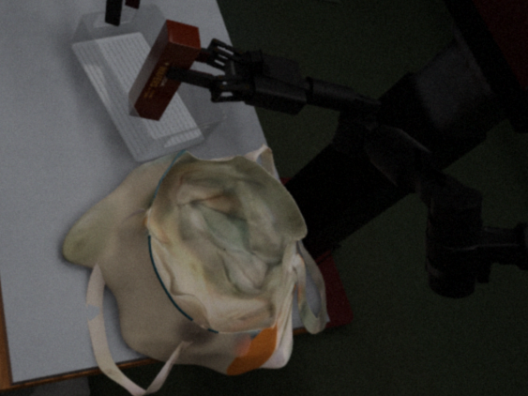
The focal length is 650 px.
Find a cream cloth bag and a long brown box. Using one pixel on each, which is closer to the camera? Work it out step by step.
Cream cloth bag: at (246, 329), depth ≈ 89.3 cm
Long brown box: at (152, 98), depth ≈ 104.1 cm
Comparison: 89.3 < 104.1
Closer to the camera: cream cloth bag
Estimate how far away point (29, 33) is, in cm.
108.5
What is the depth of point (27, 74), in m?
1.04
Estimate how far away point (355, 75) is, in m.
2.54
